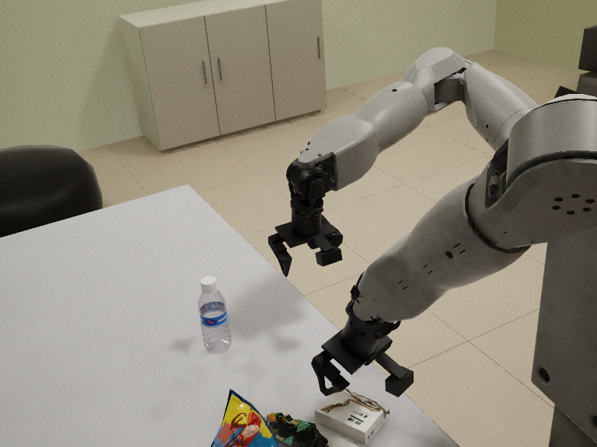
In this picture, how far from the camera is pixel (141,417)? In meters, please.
1.26

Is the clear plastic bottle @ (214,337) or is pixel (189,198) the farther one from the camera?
pixel (189,198)

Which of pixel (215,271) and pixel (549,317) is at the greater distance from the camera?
pixel (215,271)

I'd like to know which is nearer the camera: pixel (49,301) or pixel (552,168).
pixel (552,168)

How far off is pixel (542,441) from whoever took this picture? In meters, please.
2.12

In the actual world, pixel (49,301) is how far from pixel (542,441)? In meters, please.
1.50

